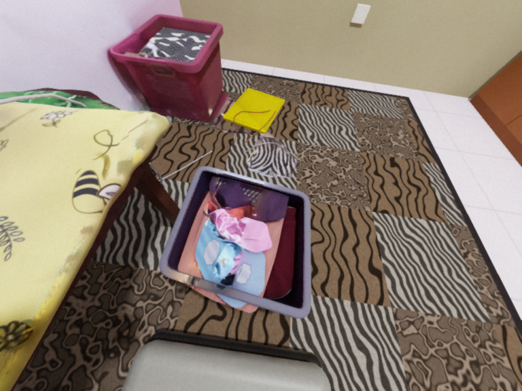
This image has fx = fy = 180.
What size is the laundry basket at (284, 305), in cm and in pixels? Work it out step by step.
Real size ≈ 40.8 cm
Edge pixels: (177, 216), (310, 258)
Size in the image = √((310 - 177)² + (258 - 216)²) = 139 px
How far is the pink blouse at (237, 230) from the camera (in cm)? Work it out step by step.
Real size ≈ 17.9 cm
Edge pixels: (214, 223), (271, 242)
Size in the image = √((271 - 214)² + (242 - 223)²) = 60 px
Depth = focal length · real size / size in the image = 180 · 17.9 / 60 = 53.7 cm
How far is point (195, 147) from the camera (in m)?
0.970
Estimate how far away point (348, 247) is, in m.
0.757
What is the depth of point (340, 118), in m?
1.206
